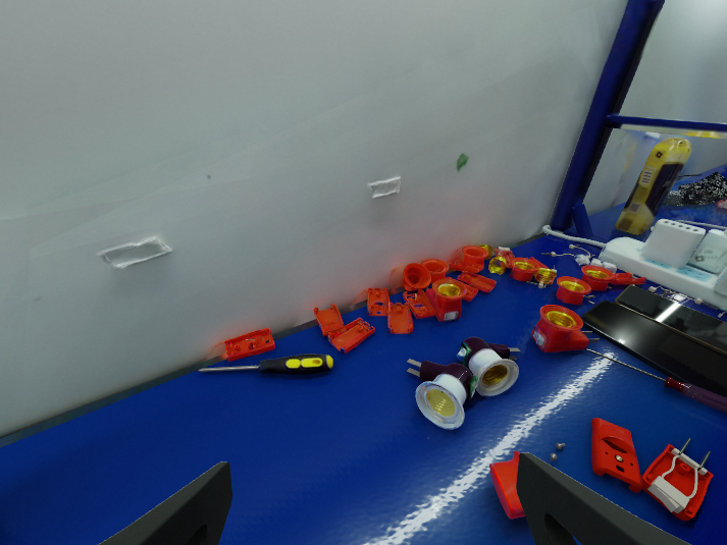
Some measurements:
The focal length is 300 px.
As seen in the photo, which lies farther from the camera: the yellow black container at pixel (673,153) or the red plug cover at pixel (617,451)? Probably the yellow black container.
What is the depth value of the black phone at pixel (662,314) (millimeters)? Somewhere near 404 mm.
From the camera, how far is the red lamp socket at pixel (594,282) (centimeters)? Roughly 45.9 cm from the viewpoint.
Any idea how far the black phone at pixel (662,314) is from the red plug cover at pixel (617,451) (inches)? It's about 10.0 in.
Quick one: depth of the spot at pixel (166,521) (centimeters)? I'd estimate 6.7 cm.
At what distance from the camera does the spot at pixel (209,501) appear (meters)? About 0.083 m from the camera.
